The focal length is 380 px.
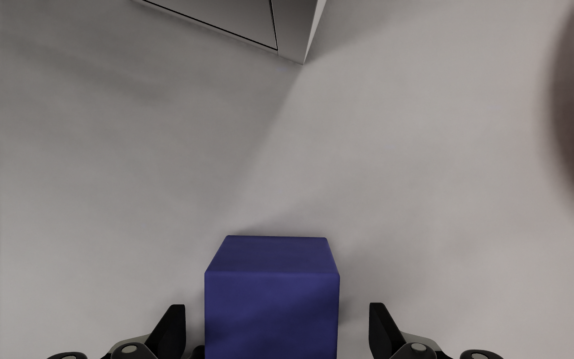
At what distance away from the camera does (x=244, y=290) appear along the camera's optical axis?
0.168m

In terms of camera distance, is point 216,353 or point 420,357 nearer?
point 420,357

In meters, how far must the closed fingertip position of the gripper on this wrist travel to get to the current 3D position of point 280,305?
0.025

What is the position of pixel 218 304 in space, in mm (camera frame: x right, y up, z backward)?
(-30, -55, -168)

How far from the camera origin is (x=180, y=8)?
0.183 metres

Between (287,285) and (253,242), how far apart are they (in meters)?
0.049

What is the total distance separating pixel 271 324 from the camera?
16.9 centimetres

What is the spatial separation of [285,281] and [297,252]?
29 mm

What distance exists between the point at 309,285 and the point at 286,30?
10.6 centimetres

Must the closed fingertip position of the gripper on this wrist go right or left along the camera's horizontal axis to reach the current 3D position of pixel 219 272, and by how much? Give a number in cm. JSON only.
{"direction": "left", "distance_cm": 2.5}

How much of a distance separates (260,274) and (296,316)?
0.025 m

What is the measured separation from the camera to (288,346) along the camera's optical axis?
0.560 feet

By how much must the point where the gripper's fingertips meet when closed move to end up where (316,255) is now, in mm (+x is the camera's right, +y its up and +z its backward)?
(19, 28, -1)

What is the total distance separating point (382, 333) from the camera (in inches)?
6.03

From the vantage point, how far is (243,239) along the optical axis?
0.215 m

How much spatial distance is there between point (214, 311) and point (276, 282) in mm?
30

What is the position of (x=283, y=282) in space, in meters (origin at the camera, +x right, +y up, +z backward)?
(-0.001, -0.045, -0.167)

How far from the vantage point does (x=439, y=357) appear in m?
0.135

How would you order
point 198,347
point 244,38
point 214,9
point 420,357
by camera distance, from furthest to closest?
1. point 198,347
2. point 244,38
3. point 214,9
4. point 420,357

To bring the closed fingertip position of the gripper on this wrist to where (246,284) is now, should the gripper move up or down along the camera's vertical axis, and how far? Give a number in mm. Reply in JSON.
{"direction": "up", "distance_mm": 20}

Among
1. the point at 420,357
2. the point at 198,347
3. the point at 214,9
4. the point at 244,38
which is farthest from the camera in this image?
the point at 198,347

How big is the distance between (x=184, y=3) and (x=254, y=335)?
0.494 feet

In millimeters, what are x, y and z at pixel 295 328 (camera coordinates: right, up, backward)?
(4, -66, -170)

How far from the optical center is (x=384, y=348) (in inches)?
5.92

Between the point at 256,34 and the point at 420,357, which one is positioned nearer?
the point at 420,357

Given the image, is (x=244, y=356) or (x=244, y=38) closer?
(x=244, y=356)

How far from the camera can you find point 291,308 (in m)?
0.169
